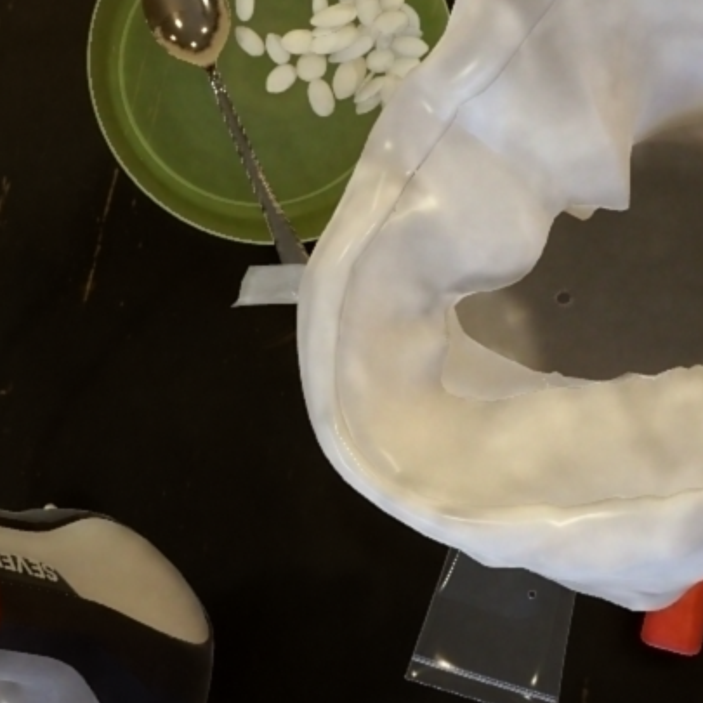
Given the spot at (613, 268) and the spot at (610, 471), return the one closer to the camera.
a) the spot at (610, 471)
b) the spot at (613, 268)
a
Depth to the spot at (620, 563), please.
a) 263.2cm
b) 43.6cm
c) 79.4cm
d) 144.5cm
c
Depth of the spot at (82, 455) from the viewer?
a) 19.7cm
b) 62.4cm
c) 111.1cm
d) 35.1cm
c
distance camera the spot at (630, 485)
a) 152.6cm
b) 560.6cm
c) 292.5cm
d) 79.6cm
d
For this image, is the camera closer to the spot at (99, 381) or not, when compared with the spot at (334, 262)?
a) Yes
b) No
b
What is the distance between the spot at (613, 268) and the spot at (620, 563), measured point to point?
a) 31.0cm
b) 67.7cm
a
